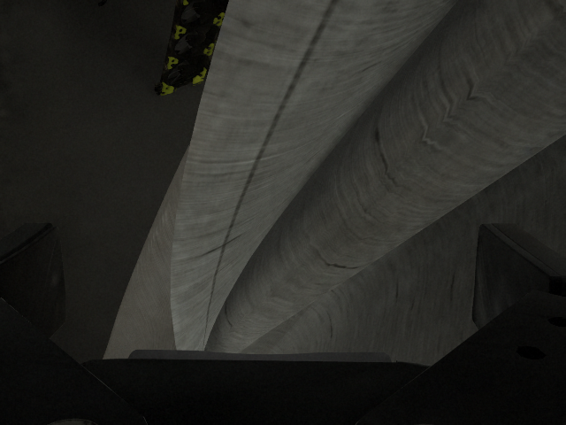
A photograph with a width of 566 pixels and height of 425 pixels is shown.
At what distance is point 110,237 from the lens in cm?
150.8

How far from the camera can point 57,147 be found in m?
1.552

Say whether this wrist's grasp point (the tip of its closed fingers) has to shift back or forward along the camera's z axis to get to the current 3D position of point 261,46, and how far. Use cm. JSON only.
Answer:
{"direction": "back", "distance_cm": 2.4}

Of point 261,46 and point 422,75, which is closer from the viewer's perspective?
point 261,46

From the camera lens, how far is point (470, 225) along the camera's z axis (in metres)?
0.315

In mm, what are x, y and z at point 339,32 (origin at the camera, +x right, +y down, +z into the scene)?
(11, -34, 122)

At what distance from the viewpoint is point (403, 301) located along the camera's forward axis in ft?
1.173

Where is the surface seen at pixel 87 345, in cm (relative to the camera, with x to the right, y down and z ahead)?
(-42.6, 29.1, 140.1)

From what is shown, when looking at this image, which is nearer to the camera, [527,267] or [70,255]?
[527,267]

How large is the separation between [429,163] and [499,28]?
0.043 meters

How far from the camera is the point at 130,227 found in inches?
60.35

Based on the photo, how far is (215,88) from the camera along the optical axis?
0.133 metres

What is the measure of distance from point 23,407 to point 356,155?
0.161 metres

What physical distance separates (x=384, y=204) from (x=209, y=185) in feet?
0.195

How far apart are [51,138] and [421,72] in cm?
151.4

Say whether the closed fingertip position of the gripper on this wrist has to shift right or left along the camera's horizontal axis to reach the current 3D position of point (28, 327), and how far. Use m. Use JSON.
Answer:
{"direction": "left", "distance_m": 0.023}

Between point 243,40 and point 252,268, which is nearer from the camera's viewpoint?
point 243,40

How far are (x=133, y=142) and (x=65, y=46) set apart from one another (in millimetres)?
317

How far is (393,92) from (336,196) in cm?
4.1

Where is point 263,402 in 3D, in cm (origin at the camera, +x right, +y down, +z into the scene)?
(-0.2, 1.8, 6.1)

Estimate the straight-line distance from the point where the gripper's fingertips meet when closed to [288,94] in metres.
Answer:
0.035

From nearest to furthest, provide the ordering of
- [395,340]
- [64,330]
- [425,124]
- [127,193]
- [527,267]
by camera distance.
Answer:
[527,267]
[425,124]
[395,340]
[64,330]
[127,193]

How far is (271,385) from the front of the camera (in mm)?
65

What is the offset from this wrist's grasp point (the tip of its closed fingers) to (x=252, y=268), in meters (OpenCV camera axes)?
(-0.011, 0.017, 0.141)

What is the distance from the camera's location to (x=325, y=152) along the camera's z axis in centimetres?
19.6

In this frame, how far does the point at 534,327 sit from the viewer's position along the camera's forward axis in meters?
0.064

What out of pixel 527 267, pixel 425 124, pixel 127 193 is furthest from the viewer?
pixel 127 193
